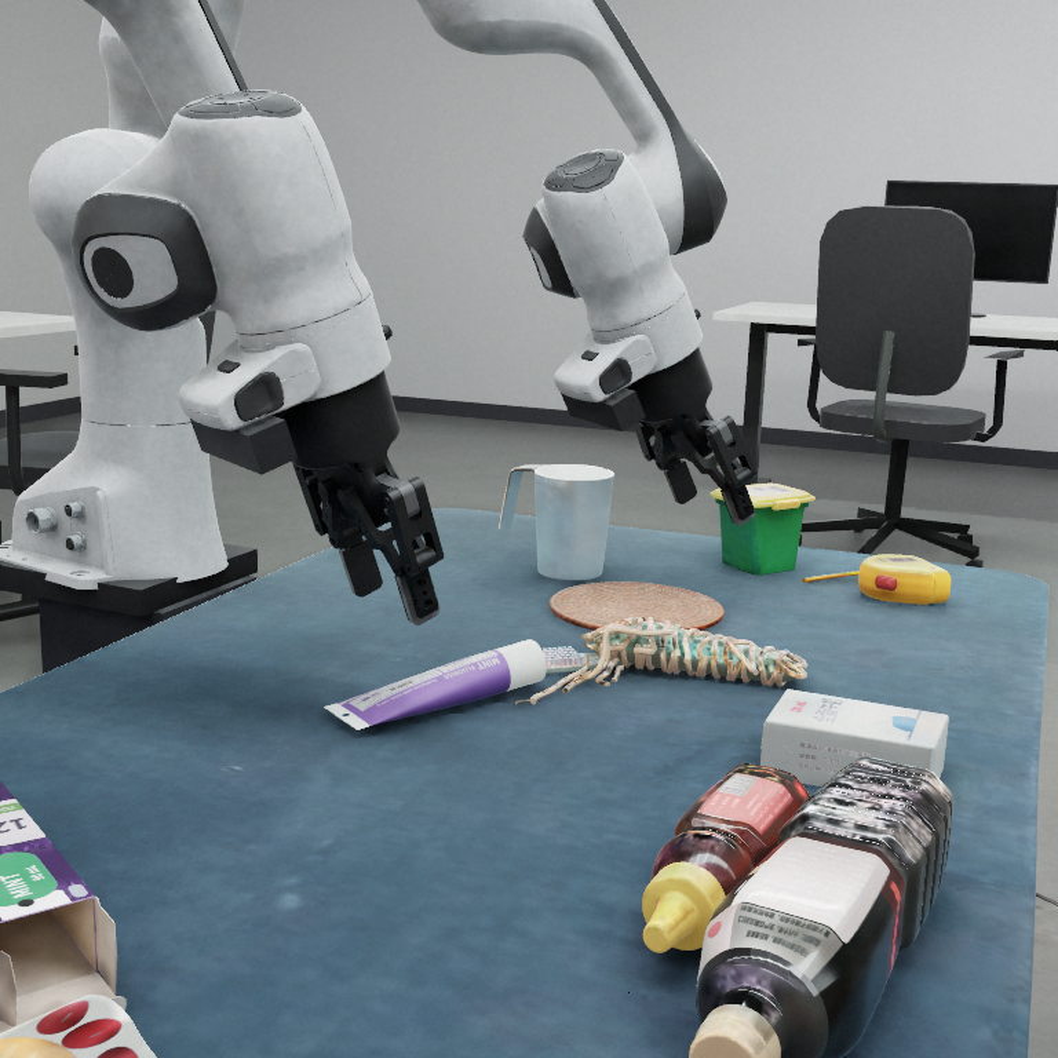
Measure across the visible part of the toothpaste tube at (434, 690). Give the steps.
Physical span ≈ 13.0 cm
Edge pixels: (341, 719), (509, 667)
Span in the image = √((509 − 341)² + (719 − 667)²) = 176 px
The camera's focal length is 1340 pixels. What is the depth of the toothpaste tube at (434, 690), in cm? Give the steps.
Depth = focal length × physical span / span in the image = 1340 × 13.0 / 176 = 99.0 cm
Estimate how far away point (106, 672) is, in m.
1.014
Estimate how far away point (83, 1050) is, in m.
0.516
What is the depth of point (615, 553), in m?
1.424
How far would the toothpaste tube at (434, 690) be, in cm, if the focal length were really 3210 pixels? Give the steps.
Depth = focal length × physical span / span in the image = 3210 × 13.0 / 176 = 237.1 cm
